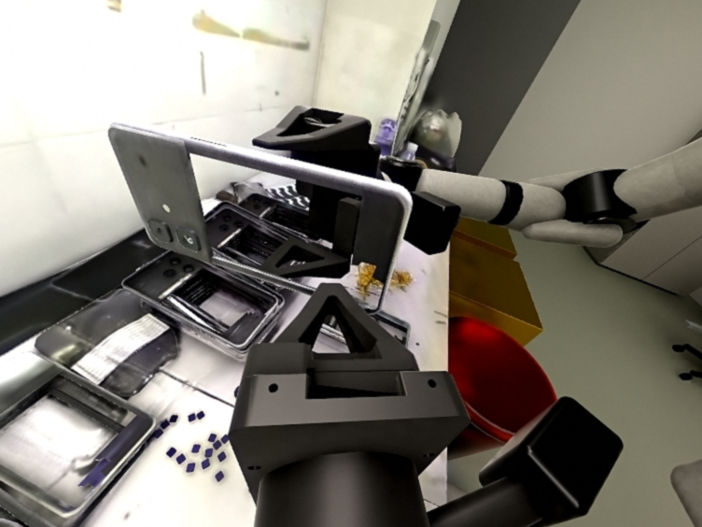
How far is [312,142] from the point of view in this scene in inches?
6.44

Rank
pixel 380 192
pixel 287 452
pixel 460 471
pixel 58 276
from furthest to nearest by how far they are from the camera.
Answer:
pixel 460 471
pixel 58 276
pixel 380 192
pixel 287 452

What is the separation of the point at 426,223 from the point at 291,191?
53.0 cm

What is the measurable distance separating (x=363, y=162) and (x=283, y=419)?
0.674ft

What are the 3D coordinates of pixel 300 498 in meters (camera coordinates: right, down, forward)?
(-0.014, 0.065, 0.073)

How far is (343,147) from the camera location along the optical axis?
0.18 meters

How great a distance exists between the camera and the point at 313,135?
0.548 feet

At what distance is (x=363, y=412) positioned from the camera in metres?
0.07

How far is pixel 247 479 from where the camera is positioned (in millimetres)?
87

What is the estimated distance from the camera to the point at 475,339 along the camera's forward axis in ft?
3.41

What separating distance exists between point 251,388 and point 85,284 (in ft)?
1.53

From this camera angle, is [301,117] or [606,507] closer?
[301,117]

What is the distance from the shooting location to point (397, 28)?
2.471 ft

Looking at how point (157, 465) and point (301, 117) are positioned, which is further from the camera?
point (157, 465)

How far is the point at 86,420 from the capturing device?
26.9 centimetres

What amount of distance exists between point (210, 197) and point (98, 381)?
44.8 cm

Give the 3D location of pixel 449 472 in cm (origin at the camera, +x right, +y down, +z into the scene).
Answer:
(37.7, 79.4, 99.3)

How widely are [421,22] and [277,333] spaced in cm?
90.2

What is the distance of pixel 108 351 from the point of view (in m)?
0.31

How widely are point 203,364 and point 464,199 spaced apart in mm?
413

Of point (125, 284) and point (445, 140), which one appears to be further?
point (445, 140)

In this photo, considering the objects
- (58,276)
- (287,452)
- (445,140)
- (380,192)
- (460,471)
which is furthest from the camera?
(445,140)

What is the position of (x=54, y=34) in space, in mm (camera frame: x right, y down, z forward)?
(-329, -255, 290)
